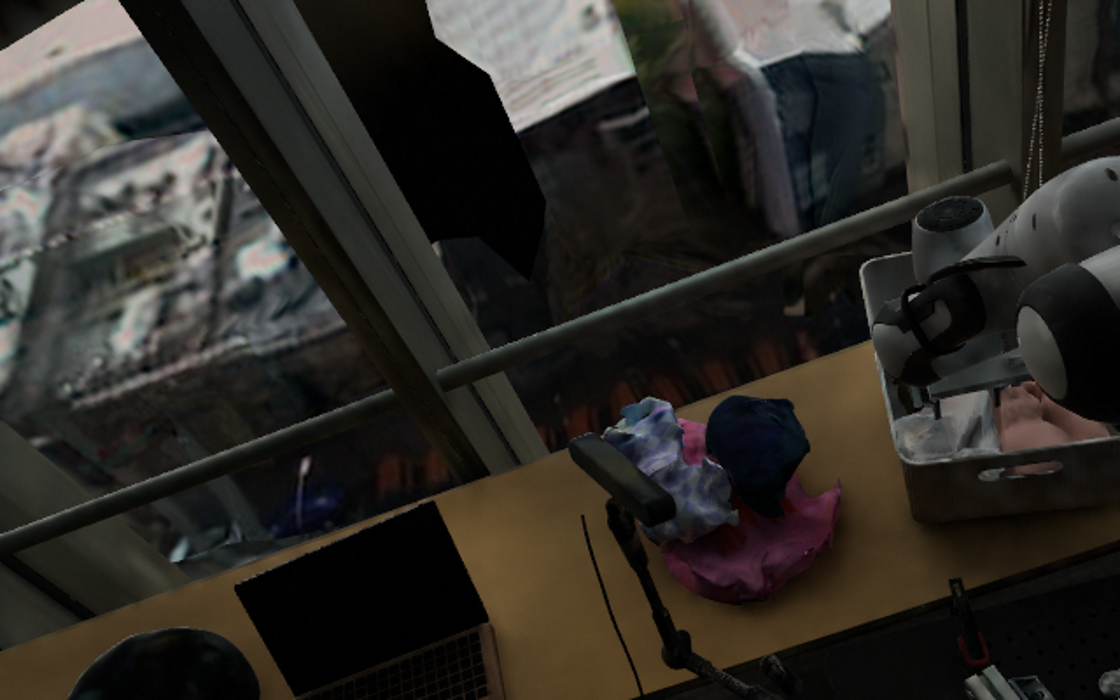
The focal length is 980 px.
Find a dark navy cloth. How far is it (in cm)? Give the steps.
Pixel: (737, 429)
Endpoints: (705, 428), (797, 467)
Size in pixels = √((797 - 705)² + (467 - 428)²) = 100 px
Physical size ≈ 14.6 cm
Distance = focal length · physical size / size in pixels = 980 · 14.6 / 100 = 143.1 cm
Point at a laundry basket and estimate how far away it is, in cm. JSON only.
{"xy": [926, 496], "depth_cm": 129.9}
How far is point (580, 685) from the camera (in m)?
1.363
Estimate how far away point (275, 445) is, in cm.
162.6
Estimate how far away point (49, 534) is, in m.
1.675
